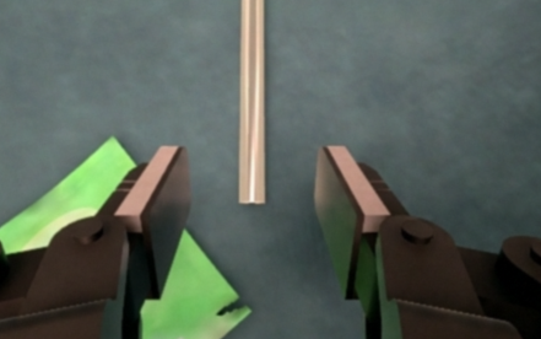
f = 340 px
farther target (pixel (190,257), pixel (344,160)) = pixel (190,257)
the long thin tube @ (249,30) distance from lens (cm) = 15.7
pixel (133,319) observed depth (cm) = 6.5
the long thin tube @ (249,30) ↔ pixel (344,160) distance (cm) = 9.7
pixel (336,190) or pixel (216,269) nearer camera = pixel (336,190)
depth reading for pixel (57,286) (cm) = 4.8
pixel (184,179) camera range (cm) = 9.6
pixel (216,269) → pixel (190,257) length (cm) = 1.2
